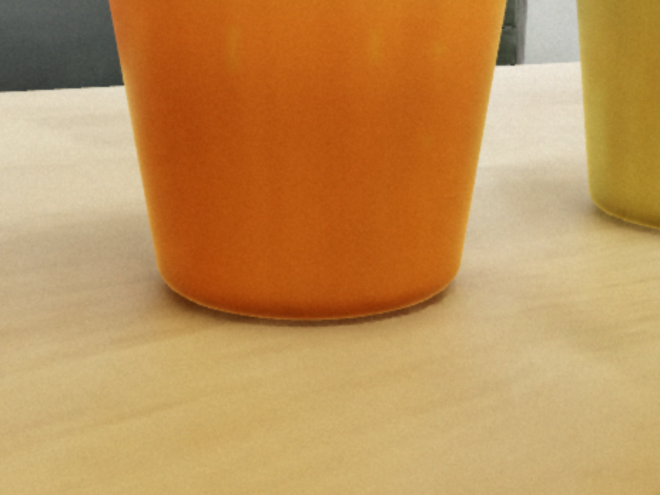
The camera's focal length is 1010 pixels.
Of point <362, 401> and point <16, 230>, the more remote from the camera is point <16, 230>.
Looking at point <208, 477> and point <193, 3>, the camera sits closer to point <208, 477>.
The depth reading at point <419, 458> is 122 mm.
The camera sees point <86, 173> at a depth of 280 mm.
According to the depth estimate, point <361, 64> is 150 mm from the camera.
